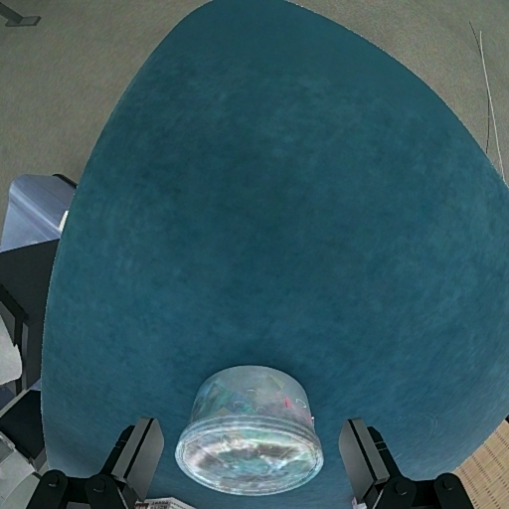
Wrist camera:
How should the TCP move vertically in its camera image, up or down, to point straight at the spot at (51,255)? up
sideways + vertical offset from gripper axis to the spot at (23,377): 12.4 in to the left, then 4.1 in down
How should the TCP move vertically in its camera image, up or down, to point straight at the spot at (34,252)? up
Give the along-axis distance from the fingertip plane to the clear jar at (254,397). 1.7 in
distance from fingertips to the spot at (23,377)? 13.6 in
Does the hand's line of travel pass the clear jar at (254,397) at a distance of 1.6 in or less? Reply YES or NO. YES
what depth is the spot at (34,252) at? 11.3 in
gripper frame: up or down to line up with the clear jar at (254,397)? down
